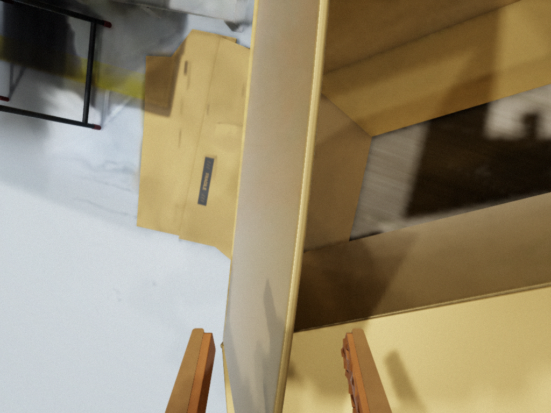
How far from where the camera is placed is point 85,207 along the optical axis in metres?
1.614

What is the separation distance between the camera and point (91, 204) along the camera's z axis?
1.604 meters

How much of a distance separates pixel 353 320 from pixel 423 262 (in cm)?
11.5

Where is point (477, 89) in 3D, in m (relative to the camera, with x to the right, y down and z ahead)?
(0.315, -0.183, 0.475)

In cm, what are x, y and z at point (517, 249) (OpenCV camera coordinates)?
(20.9, 3.7, 26.3)

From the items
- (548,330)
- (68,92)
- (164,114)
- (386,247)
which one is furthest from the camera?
(68,92)

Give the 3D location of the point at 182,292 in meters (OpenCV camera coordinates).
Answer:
(-0.478, 0.440, 1.559)

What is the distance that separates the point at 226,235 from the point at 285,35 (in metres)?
1.336

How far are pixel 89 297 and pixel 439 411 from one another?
1.923m

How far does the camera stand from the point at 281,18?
141mm

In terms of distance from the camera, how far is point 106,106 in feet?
4.932

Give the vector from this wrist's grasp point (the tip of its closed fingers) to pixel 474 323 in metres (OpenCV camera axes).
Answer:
(0.131, 0.027, 0.087)

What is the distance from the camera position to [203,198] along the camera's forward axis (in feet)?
4.674

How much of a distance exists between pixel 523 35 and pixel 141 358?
6.483 feet

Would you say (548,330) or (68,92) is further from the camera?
(68,92)

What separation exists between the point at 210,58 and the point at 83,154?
2.738 feet

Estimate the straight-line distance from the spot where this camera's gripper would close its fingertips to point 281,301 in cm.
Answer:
1.4

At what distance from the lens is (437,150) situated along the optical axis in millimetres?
523

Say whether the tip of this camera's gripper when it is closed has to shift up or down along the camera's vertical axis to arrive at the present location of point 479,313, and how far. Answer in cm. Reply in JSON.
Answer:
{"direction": "down", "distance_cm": 2.1}

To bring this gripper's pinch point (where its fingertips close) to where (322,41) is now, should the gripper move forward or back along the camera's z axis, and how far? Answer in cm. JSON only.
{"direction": "back", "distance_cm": 1.9}

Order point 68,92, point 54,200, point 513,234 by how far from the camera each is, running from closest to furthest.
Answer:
point 513,234
point 68,92
point 54,200

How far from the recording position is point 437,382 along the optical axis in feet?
0.649

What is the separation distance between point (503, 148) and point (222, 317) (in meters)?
1.375

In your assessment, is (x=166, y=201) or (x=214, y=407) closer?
(x=166, y=201)

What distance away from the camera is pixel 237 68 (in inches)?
51.46

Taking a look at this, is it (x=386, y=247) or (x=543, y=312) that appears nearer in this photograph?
(x=543, y=312)

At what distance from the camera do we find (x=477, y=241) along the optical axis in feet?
1.020
